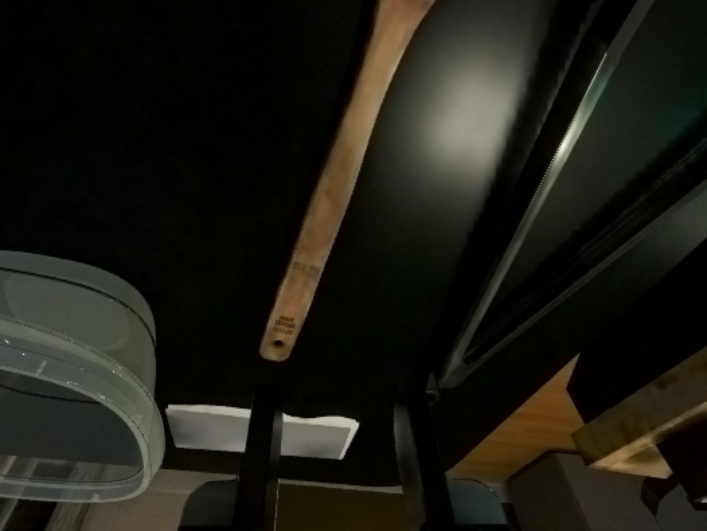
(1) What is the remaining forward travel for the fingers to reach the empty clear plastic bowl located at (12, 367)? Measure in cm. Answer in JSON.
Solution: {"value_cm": 2.0}
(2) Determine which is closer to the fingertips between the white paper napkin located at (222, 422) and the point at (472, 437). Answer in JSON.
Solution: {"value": "white paper napkin located at (222, 422)"}
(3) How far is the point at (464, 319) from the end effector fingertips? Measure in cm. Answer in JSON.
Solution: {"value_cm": 13.9}
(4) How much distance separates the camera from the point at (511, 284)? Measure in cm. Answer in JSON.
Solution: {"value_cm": 23.5}
